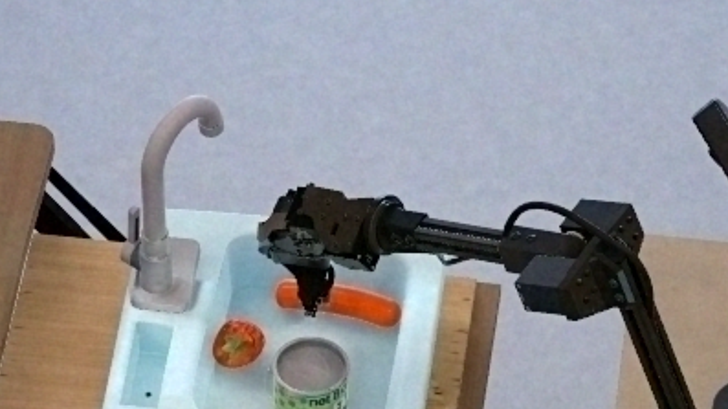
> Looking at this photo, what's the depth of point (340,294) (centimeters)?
351 cm.
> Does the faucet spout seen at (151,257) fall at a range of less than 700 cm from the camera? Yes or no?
Yes.
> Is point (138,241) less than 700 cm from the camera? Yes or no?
Yes.
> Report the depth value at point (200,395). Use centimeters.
344 cm.
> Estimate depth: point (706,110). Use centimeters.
327 cm.
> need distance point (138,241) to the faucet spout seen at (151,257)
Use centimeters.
3 cm.
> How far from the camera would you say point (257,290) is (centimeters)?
355 cm.
